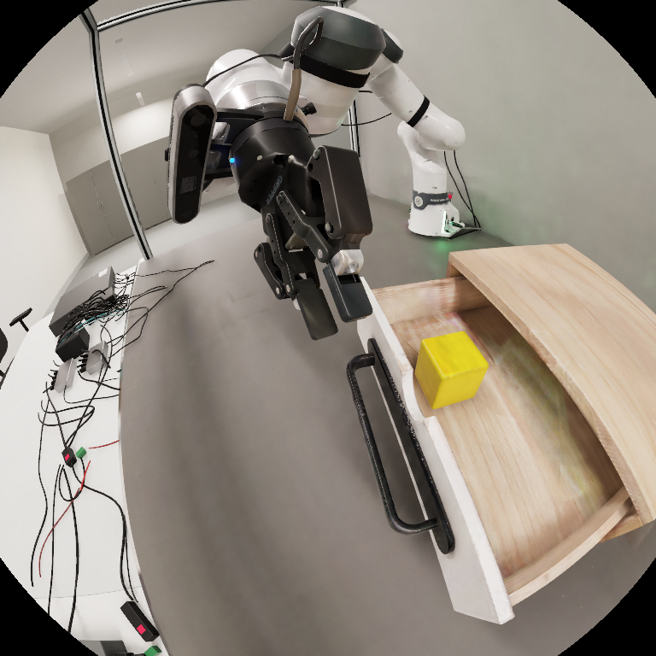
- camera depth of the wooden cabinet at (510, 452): 19.4cm.
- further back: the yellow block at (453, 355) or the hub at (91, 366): The hub.
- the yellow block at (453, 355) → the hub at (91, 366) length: 74.4cm.
